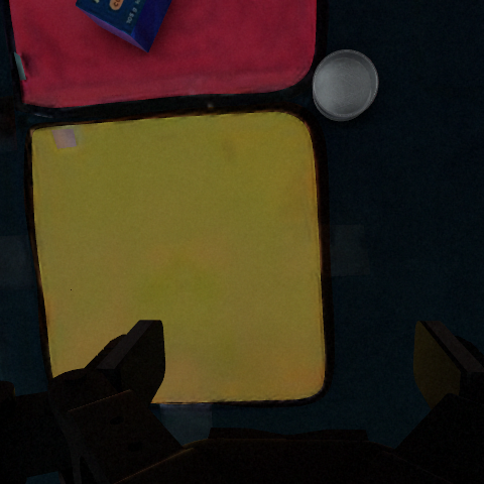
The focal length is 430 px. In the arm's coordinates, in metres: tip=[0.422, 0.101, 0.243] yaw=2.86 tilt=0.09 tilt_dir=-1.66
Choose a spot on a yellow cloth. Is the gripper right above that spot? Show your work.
Yellow cloth: pixel (133, 214)
Where the gripper would land: (292, 248)
Error right in the picture ≈ -0.157 m
Error up in the picture ≈ 0.034 m
Picture right, in the arm's axes = (cos(yaw), sin(yaw)) = (cos(2.86), sin(2.86)) = (-0.961, 0.278)
Picture up, in the arm's axes = (-sin(yaw), cos(yaw)) = (-0.278, -0.961)
Move = error right * picture right + error up * picture up = -0.157 * (-0.961, 0.278) + 0.034 * (-0.278, -0.961) = (0.141, -0.076) m
Target = tip + move = (0.422, 0.101) + (0.141, -0.076) = (0.563, 0.025) m
Distance to move = sqrt(0.141^2 + (-0.076)^2) = 0.160 m
Lined up (within 0.02 m)? 0.160 >= 0.02, so no
